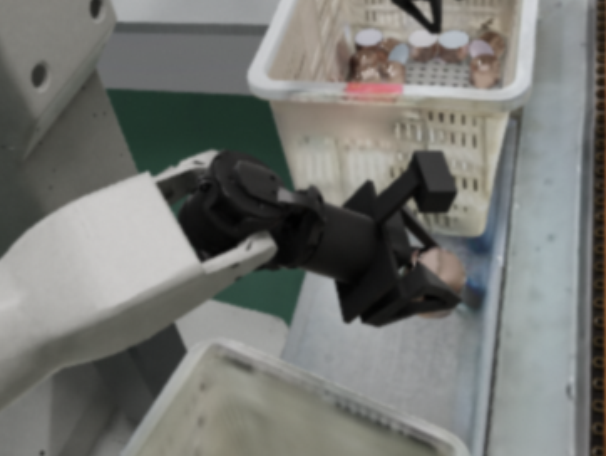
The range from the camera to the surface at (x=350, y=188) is 116.5 centimeters.
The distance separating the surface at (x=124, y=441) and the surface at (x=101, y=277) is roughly 104.0 centimeters.
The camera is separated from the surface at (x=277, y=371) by 78.9 centimeters.
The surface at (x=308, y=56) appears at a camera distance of 123.7 centimeters.
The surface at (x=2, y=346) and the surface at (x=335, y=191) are 74.2 centimeters apart.
